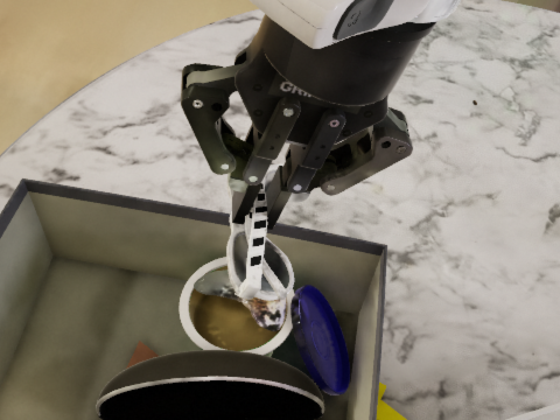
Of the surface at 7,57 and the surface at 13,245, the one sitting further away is the surface at 7,57.
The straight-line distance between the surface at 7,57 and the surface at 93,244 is 122.2 cm.
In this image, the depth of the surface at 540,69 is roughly 83.8 cm.
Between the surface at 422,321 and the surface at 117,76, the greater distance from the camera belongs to the surface at 117,76.
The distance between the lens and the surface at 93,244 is 61.9 cm.
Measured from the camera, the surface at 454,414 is 61.1 cm away.
